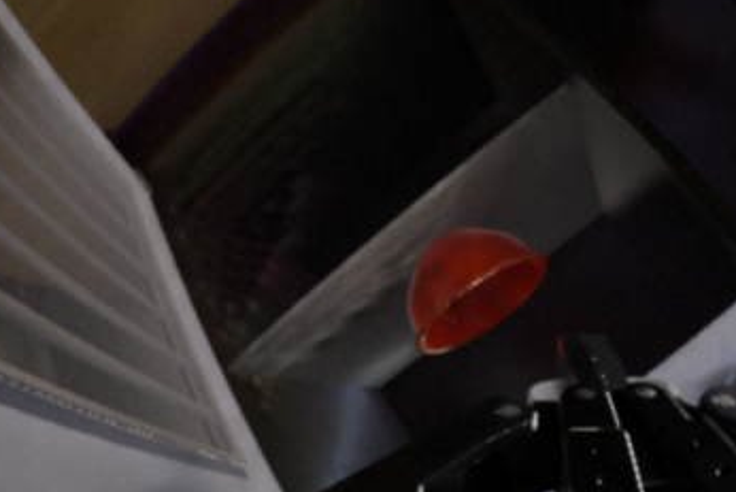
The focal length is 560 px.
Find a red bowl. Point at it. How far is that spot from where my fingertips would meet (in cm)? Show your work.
Where the fingertips would meet: pixel (579, 365), depth ~ 16.9 cm
Red bowl: pixel (475, 273), depth ~ 34.7 cm
Ahead = object depth - fingertip depth = 34.7 - 16.9 = 17.8 cm
Right of the fingertips ~ -2.4 cm
Down from the fingertips ~ -3.8 cm
Distance = sqrt(ahead**2 + right**2 + down**2) = sqrt(17.8**2 + (-2.4)**2 + (-3.8)**2) = 18.4 cm
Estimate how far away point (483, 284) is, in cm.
43.8
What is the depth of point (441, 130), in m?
0.587
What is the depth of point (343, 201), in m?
0.592
